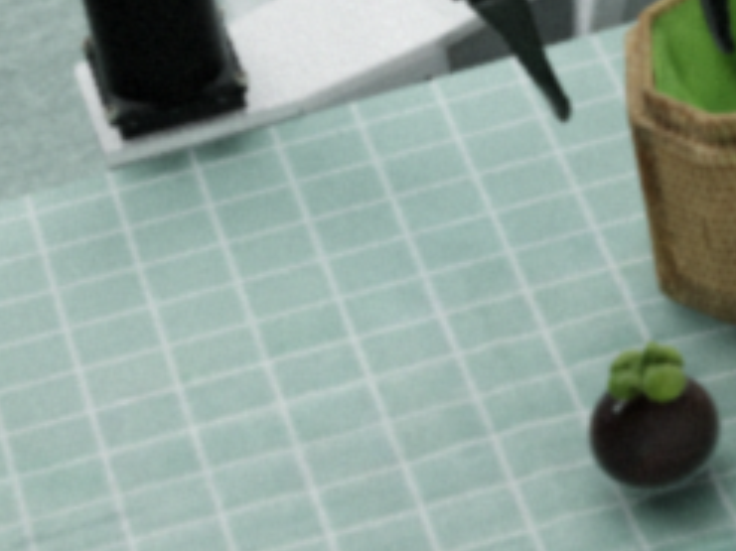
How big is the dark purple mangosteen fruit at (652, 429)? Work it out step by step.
True span ≈ 6.7 cm
Endpoints: (609, 369), (689, 479)
Apparent span = √((689 - 609)² + (479 - 369)²) = 136 px
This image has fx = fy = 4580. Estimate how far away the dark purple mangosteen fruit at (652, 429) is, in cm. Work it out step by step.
Distance from the camera = focal length × true span / apparent span = 4580 × 6.7 / 136 = 225.6 cm
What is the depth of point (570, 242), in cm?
240.6
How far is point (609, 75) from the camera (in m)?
2.526
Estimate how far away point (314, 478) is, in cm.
228.0
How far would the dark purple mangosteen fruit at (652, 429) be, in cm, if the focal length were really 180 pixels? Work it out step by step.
Distance from the camera = focal length × true span / apparent span = 180 × 6.7 / 136 = 8.9 cm
